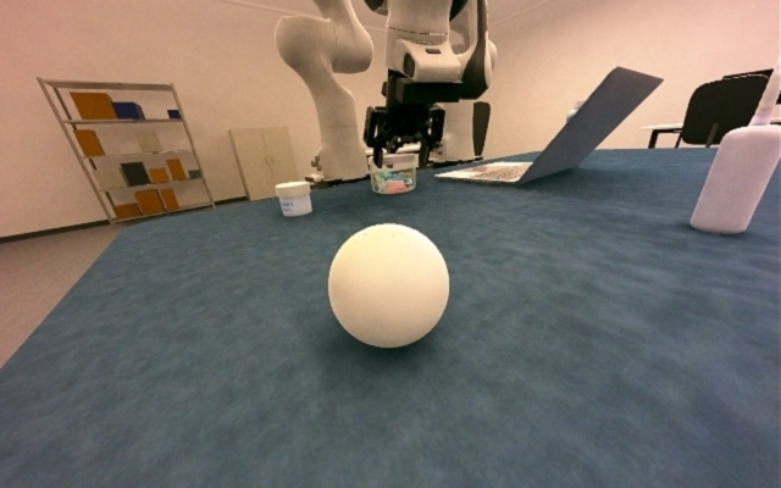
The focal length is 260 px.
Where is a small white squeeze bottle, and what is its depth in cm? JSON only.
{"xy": [748, 145], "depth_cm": 21.3}
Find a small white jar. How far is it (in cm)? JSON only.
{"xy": [299, 205], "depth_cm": 42.1}
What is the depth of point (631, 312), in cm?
15.1
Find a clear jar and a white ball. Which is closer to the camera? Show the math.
Clear jar: at (385, 177), depth ≈ 52.2 cm
White ball: at (391, 290), depth ≈ 10.9 cm
Depths: 10.9 < 52.2
Answer: white ball
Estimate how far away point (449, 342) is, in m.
0.141
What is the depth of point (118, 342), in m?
0.163
